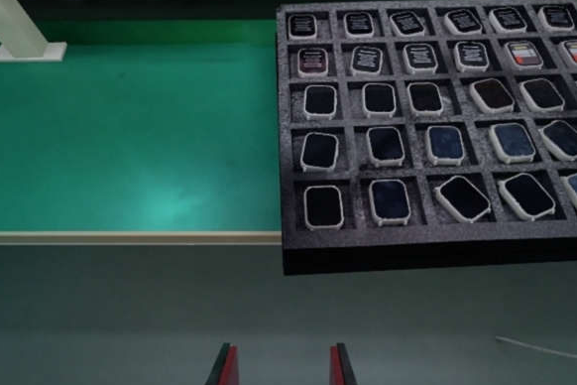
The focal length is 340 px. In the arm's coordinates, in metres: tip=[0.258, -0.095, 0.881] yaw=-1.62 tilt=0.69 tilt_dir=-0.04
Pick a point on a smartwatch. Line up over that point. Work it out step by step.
Smartwatch: pixel (421, 98)
Going straight down, the gripper lands at: (297, 380)
Offset right in the image: about 0.154 m
Offset up in the image: about 0.296 m
Image right, in the arm's axes = (cos(yaw), sin(yaw)) = (cos(-1.62), sin(-1.62)) = (-0.049, -0.999)
Image up, in the arm's axes = (-sin(yaw), cos(yaw)) = (0.999, -0.049)
Move = offset right * image right + offset up * image up = 0.154 * (-0.049, -0.999) + 0.296 * (0.999, -0.049) = (0.288, -0.168) m
Target = tip + move = (0.258, -0.095) + (0.288, -0.168) = (0.546, -0.263) m
Length of the move = sqrt(0.288^2 + (-0.168)^2) = 0.333 m
Lined up before the move (within 0.02 m)? 0.333 >= 0.02, so no
